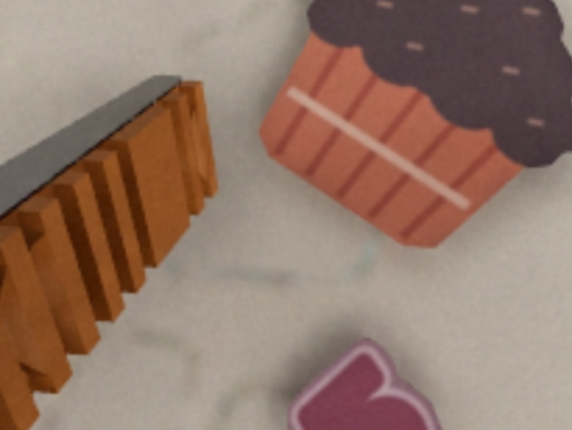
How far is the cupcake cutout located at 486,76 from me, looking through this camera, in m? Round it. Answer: 0.08 m
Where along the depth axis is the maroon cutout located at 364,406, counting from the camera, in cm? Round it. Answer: 9 cm
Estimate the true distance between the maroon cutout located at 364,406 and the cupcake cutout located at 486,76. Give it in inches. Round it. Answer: 2 in
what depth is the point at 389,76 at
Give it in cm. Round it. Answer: 9 cm
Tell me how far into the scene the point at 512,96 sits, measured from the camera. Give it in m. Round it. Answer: 0.08 m
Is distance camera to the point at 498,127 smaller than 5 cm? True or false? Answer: false
